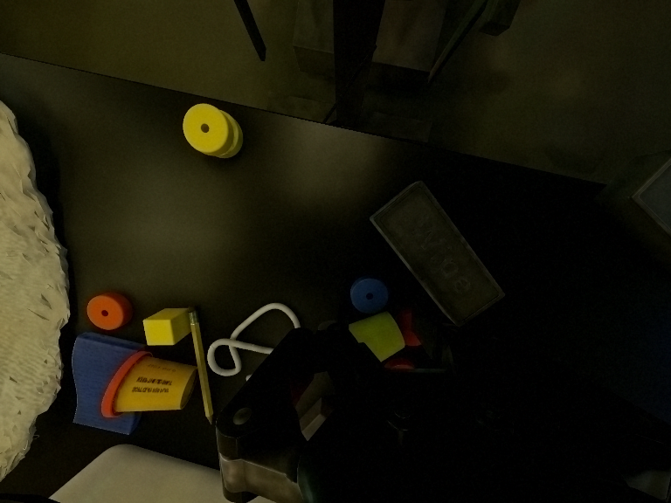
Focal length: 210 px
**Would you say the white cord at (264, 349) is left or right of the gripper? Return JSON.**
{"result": "left"}

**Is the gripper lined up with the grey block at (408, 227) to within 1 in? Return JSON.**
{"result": false}

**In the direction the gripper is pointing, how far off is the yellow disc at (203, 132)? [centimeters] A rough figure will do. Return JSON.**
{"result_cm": 2}

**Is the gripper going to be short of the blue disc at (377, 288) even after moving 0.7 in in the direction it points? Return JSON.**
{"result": true}

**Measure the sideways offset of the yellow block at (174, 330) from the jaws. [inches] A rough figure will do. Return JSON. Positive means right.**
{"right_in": -7}

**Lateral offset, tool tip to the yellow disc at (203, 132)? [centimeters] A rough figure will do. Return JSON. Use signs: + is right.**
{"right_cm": -14}

